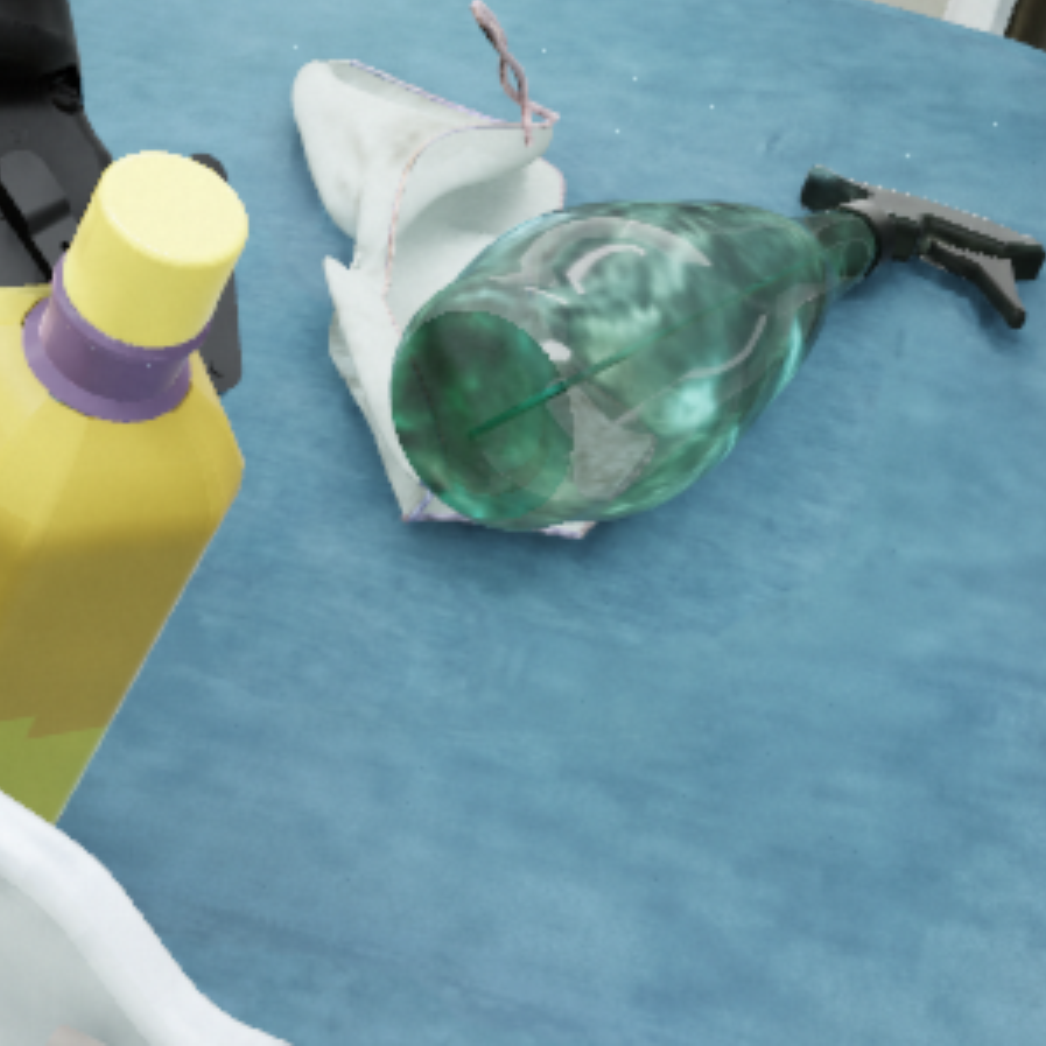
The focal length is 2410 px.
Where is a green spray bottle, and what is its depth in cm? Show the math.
Position in the image: (687, 327)
Endpoints: (518, 227), (734, 443)
Span in the image = √((734 − 518)² + (443 − 227)²) = 305 px
Real span ≈ 9.2 cm
Distance from the camera = focal length × real span / span in the image = 2410 × 9.2 / 305 = 72.7 cm
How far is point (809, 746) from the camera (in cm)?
69.9
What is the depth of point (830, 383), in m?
0.85
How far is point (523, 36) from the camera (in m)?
1.03
